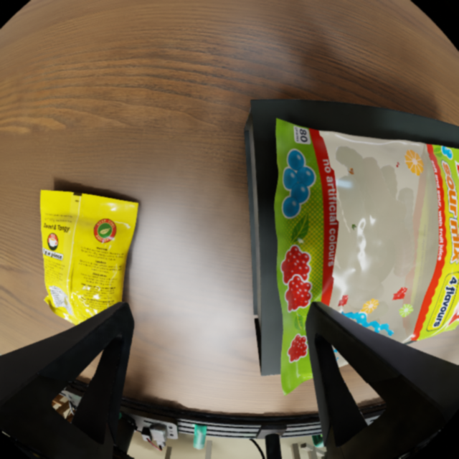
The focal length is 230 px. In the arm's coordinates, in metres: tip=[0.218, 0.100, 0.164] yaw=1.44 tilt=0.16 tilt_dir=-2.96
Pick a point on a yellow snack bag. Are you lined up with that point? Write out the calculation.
Yellow snack bag: pixel (95, 244)
Where the gripper would land: (226, 236)
Offset right in the image ≈ -0.120 m
Offset up in the image ≈ -0.004 m
Image right, in the arm's axes = (cos(yaw), sin(yaw)) = (cos(1.44), sin(1.44)) = (0.130, 0.991)
Image up, in the arm's axes = (-sin(yaw), cos(yaw)) = (-0.991, 0.130)
Move = offset right × image right + offset up × image up = -0.120 × (0.130, 0.991) + (-0.004) × (-0.991, 0.130) = (-0.012, -0.119) m
New position = tip + move = (0.218, 0.100) + (-0.012, -0.119) = (0.206, -0.019) m
Distance to move = √((-0.012)² + (-0.119)²) = 0.120 m
Lined up (within 0.02 m)? 0.120 ≥ 0.02, so no
